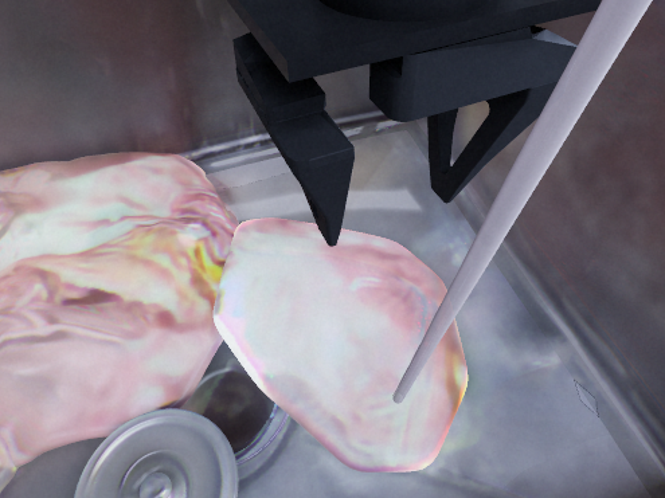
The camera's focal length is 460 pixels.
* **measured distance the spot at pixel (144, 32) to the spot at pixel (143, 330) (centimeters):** 20
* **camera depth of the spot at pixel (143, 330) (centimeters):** 29
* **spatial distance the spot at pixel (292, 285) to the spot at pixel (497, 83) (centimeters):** 19
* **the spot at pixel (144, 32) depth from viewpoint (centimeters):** 31
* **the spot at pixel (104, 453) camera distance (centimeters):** 25
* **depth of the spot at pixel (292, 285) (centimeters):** 30
